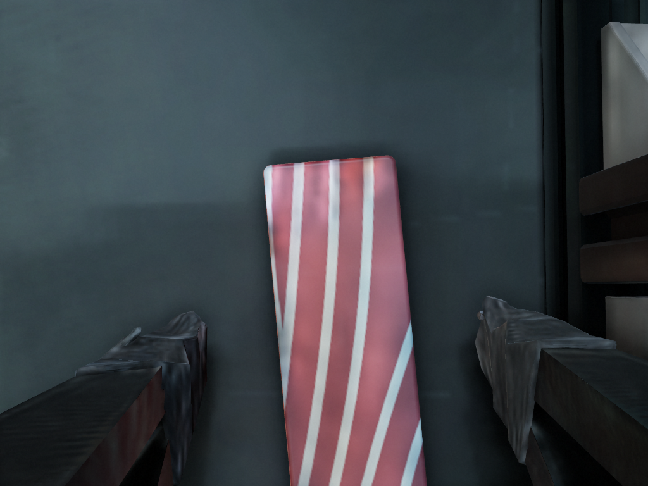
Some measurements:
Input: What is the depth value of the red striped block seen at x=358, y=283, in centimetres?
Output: 14.8cm
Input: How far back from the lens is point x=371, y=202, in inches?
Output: 5.9in
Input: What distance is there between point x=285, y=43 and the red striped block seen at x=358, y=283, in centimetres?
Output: 5.3cm
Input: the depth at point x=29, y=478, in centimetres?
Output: 8.1cm
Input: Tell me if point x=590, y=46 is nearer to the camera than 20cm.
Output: yes
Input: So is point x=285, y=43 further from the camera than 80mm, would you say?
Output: yes
